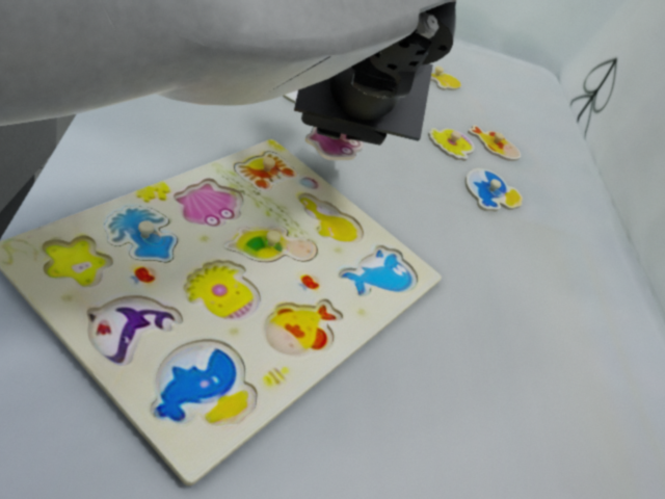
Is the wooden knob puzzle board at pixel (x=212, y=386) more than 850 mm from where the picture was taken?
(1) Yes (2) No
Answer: 2
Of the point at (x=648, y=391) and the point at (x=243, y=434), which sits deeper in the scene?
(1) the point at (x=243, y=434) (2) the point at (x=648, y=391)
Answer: 2
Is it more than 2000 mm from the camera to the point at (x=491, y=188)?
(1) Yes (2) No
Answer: 2
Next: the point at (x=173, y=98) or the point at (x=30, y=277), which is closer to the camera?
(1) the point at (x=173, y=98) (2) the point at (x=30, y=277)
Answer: 1
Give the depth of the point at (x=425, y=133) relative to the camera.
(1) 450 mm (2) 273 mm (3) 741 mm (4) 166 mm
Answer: 3
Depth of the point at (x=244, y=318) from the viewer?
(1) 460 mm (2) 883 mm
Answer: 1
